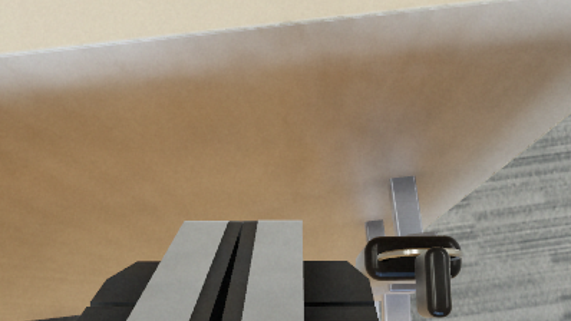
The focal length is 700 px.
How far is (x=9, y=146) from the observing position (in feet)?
0.45

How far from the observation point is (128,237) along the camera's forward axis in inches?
10.63

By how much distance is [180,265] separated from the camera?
0.07m

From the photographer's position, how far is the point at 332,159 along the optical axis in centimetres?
17.7

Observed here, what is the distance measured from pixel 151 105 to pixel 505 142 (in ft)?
0.33

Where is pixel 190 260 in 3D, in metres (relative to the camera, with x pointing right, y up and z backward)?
(-0.009, -0.010, -0.068)

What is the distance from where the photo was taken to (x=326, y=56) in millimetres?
107

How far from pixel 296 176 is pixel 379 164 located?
0.076ft

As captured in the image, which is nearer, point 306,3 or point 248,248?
point 248,248

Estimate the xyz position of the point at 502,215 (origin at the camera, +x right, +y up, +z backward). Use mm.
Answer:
(301, -76, -955)

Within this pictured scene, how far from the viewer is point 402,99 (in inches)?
5.24

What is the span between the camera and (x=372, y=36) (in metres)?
0.10

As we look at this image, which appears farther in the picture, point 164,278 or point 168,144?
point 168,144

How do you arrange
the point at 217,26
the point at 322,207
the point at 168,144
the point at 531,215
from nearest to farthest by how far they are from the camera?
the point at 217,26 → the point at 168,144 → the point at 322,207 → the point at 531,215

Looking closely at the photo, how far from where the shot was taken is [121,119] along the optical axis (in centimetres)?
12.7

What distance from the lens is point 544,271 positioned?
3.071 feet

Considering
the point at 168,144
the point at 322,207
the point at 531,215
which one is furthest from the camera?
the point at 531,215

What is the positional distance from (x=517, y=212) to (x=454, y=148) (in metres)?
0.83

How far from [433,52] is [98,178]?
0.304 feet

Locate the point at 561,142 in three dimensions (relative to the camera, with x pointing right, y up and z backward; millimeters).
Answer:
(390, 25, -975)

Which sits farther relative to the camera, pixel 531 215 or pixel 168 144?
pixel 531 215

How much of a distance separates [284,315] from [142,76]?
61mm

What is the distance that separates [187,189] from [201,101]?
3.00 inches
